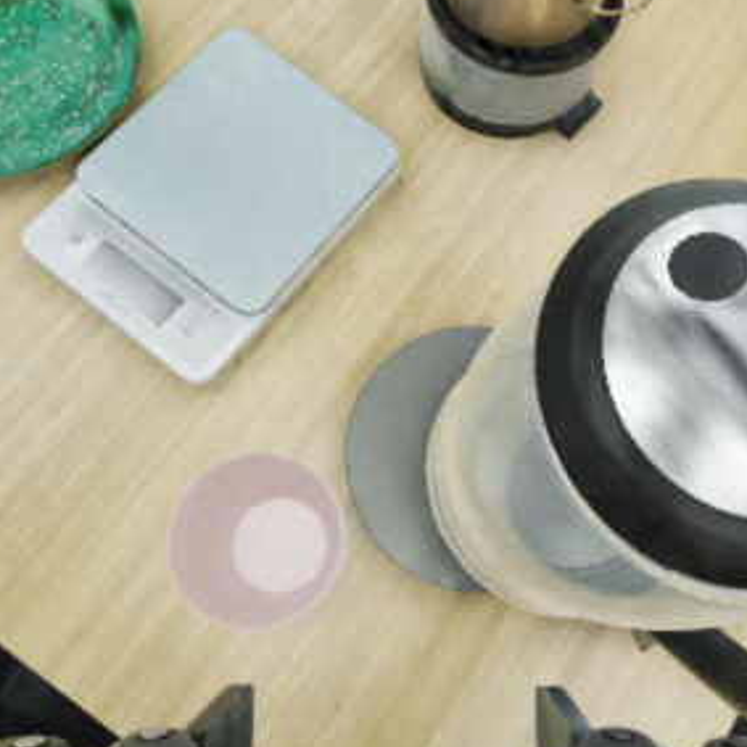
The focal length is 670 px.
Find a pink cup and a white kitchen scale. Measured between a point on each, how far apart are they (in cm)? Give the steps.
Pink cup: at (278, 529), depth ~ 37.1 cm
White kitchen scale: at (209, 252), depth ~ 40.2 cm
Difference across the image ~ 16.8 cm
Depth difference = 40.2 - 37.1 = 3.1 cm
Straight-line distance = sqrt(difference across the image**2 + depth difference**2) = sqrt(16.8**2 + 3.1**2) = 17.1 cm
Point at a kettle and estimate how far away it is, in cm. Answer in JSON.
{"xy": [724, 431], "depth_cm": 17.6}
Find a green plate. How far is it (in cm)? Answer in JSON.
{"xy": [25, 80], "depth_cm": 44.6}
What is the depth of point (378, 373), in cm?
40.2
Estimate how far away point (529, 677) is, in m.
0.38
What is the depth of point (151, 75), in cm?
45.7
